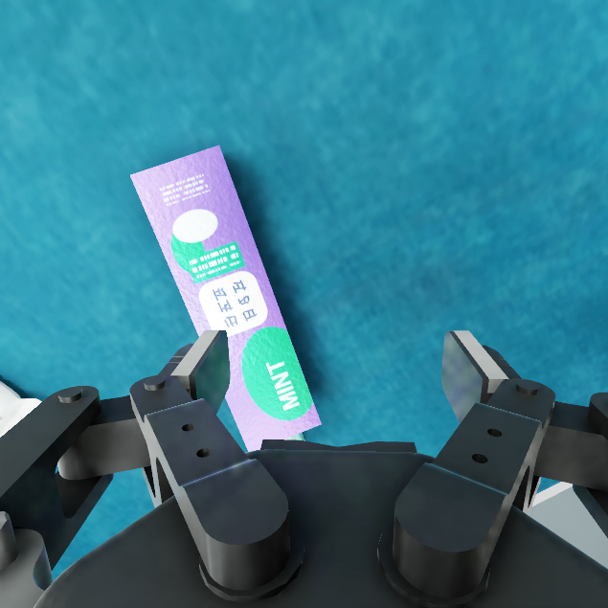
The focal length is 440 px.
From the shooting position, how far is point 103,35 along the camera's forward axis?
0.850 ft

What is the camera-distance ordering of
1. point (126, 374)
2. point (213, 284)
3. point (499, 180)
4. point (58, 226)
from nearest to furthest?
point (213, 284)
point (499, 180)
point (58, 226)
point (126, 374)

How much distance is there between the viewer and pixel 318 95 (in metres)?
0.264

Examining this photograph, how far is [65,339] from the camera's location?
32.0 cm

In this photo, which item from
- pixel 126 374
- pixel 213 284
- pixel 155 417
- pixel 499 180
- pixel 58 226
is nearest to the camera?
pixel 155 417

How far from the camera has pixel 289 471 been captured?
0.261 feet

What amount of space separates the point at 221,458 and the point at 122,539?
0.060 feet

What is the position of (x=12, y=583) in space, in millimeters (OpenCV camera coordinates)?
(-44, 42, 66)

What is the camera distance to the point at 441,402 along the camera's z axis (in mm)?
324

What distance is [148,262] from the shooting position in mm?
300

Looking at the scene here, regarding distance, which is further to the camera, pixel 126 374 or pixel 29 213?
pixel 126 374

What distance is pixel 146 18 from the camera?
255 mm

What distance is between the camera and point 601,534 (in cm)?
123.2

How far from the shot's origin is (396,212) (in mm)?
283

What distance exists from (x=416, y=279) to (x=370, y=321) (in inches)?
1.70

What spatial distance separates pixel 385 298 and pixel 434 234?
0.175ft

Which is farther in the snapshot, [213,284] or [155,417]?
[213,284]

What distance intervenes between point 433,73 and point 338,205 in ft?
0.308

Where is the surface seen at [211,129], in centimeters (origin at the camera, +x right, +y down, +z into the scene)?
(-5.8, -10.9, 27.3)

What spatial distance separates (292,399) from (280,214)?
0.395ft

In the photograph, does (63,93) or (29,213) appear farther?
(29,213)

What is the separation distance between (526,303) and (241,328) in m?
0.193

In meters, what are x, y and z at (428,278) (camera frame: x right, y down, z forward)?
(0.084, -0.018, 0.296)
